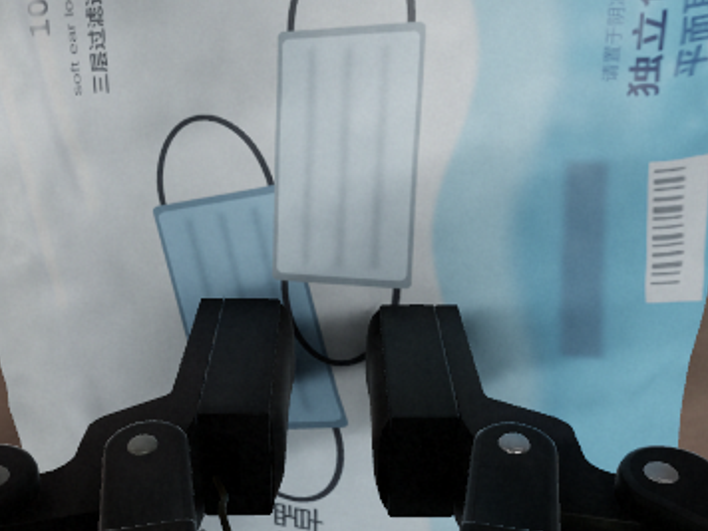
Can you estimate how far the surface at (504, 492) is from the surface at (259, 12)? I need it in inches. Just the number.

3.4

How far does the surface at (269, 176) lie from the point of view of this shot? I need it in inches. Just the number.

6.0

So how far is the surface at (464, 418) from the surface at (64, 114)? I need it in inches. Just the number.

3.4

Give me the range from the camera to the surface at (492, 476). I need it in inches. Just the number.

4.3

In this picture, how far from the camera is the surface at (30, 301)? I need it in inches. Just the number.

6.5

The surface at (259, 12) — depth? I need it in inches. Just the number.

5.5

